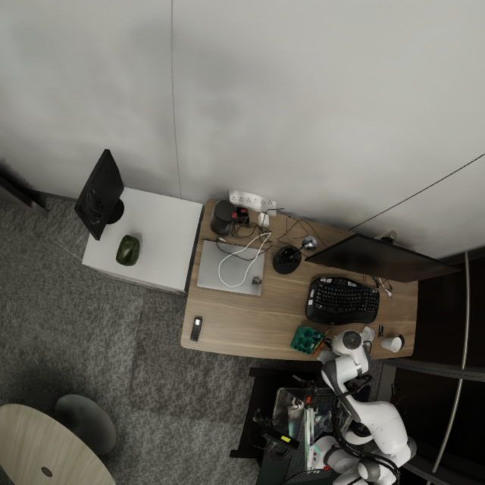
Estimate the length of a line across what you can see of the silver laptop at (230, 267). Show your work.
Actual size ≈ 30.3 cm
Edge pixels: (200, 263), (262, 273)
Size in pixels = √((262 - 200)² + (273 - 263)²) = 63 px
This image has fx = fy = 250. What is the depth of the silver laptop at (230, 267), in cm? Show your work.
Distance from the camera = focal length × actual size / size in pixels = 250 × 30.3 / 63 = 120.2 cm
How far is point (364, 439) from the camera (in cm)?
97.6
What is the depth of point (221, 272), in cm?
113.3
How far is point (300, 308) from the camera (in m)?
1.183
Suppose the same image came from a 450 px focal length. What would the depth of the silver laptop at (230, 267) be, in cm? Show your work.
Distance from the camera = focal length × actual size / size in pixels = 450 × 30.3 / 63 = 216.4 cm
